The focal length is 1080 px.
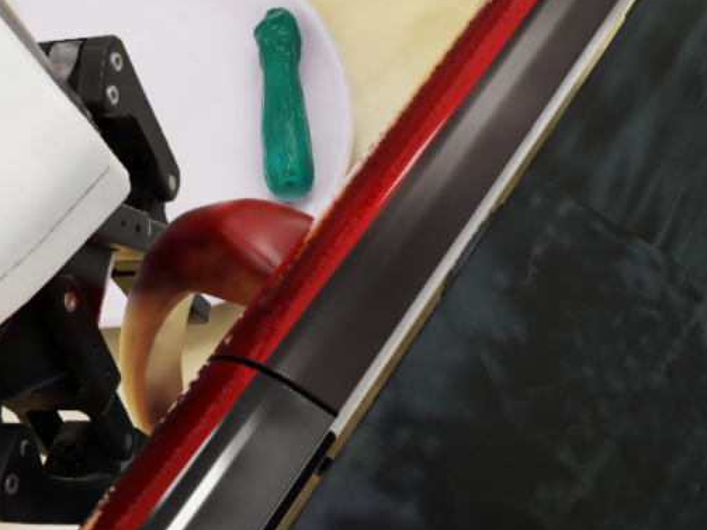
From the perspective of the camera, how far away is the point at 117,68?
302mm

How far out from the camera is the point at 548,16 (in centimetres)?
24.2

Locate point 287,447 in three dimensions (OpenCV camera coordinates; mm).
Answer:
(-12, 32, 188)

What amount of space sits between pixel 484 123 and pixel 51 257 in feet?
0.335

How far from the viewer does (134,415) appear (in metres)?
0.356

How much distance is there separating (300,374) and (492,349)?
3.7 centimetres

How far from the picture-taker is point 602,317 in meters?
0.211

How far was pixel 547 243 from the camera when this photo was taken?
215 mm

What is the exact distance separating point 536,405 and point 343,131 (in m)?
0.364

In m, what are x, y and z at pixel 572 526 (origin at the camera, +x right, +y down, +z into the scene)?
(0.039, 0.047, 0.191)

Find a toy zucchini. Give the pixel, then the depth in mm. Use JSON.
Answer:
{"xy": [294, 166], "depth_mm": 530}

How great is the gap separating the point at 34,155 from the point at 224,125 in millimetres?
417

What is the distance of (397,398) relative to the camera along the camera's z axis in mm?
195

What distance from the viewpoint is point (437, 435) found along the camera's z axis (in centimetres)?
19.4

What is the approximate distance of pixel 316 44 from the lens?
579 millimetres
